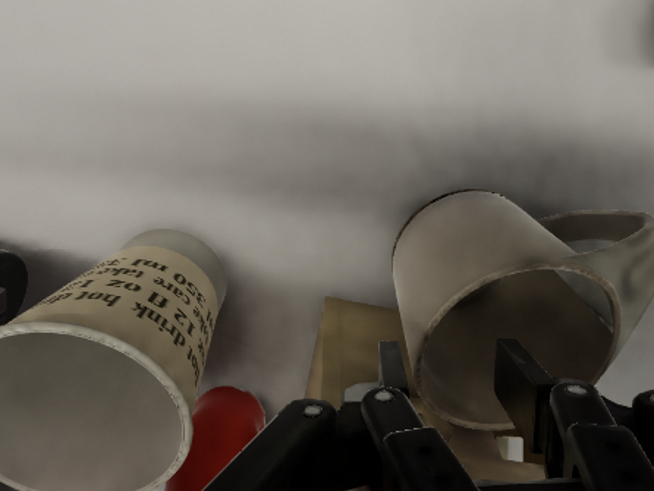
- the mug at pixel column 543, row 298 forward distance from tips along the gripper's axis: 7.9 centimetres.
- TCP delta to the paper cup at pixel column 82, row 431: Left: 15.7 centimetres, down: 5.0 centimetres, forward: 3.3 centimetres.
- the mug lateral displacement relative to the gripper: Right: 6.6 centimetres.
